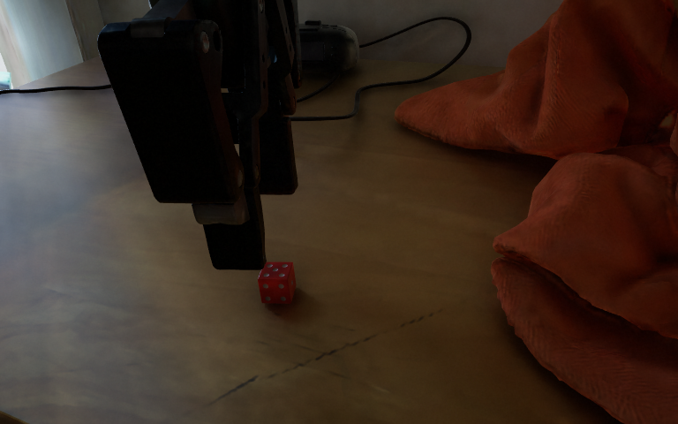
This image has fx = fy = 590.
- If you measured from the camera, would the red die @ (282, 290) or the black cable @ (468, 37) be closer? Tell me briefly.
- The red die is nearer.
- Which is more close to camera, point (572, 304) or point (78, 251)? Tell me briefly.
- Point (572, 304) is the nearer one.
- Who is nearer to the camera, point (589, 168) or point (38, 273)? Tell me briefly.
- That's point (589, 168).
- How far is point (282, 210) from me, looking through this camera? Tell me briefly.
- 35.2 centimeters.
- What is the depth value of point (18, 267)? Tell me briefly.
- It's about 32.1 centimeters away.
